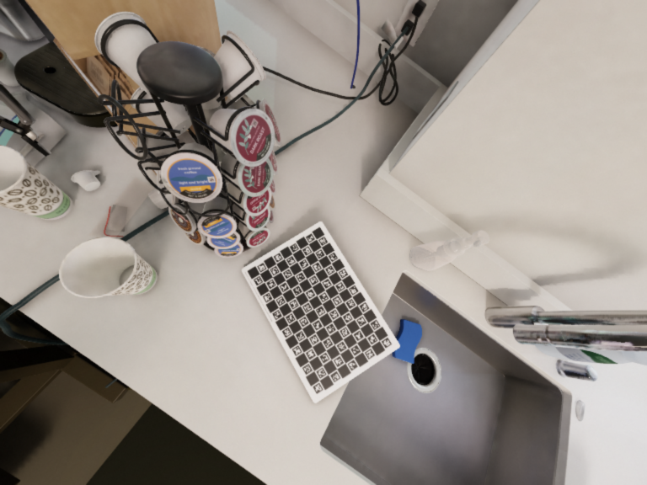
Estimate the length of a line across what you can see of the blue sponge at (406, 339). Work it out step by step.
Real span ~ 11.3 cm
Endpoints: (401, 359), (412, 322)
Apparent span = sqrt((412 - 401)**2 + (359 - 322)**2) = 39 px
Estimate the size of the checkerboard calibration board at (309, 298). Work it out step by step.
Real span ~ 30.0 cm
Endpoints: (277, 247), (358, 375)
Apparent span = sqrt((358 - 277)**2 + (375 - 247)**2) = 151 px
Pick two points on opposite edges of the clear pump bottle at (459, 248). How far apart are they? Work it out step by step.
Real span ~ 18.2 cm
Endpoints: (410, 261), (488, 242)
Apparent span = sqrt((488 - 410)**2 + (261 - 242)**2) = 80 px
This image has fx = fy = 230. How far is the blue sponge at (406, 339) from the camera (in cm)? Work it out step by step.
Depth = focal length * real span / apparent span = 230 * 11.3 / 39 = 66.6 cm
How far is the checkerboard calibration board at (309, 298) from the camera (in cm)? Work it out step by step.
Depth = focal length * real span / apparent span = 230 * 30.0 / 151 = 45.7 cm
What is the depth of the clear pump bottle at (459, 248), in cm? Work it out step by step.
Depth = focal length * real span / apparent span = 230 * 18.2 / 80 = 52.3 cm
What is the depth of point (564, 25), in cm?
24.2
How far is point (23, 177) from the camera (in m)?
0.332
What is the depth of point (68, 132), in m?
0.477
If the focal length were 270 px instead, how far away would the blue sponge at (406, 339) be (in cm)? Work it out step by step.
Depth = focal length * real span / apparent span = 270 * 11.3 / 39 = 78.2 cm
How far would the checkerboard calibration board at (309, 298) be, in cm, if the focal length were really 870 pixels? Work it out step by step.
Depth = focal length * real span / apparent span = 870 * 30.0 / 151 = 172.8 cm
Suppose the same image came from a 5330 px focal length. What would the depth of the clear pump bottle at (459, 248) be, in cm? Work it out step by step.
Depth = focal length * real span / apparent span = 5330 * 18.2 / 80 = 1212.6 cm
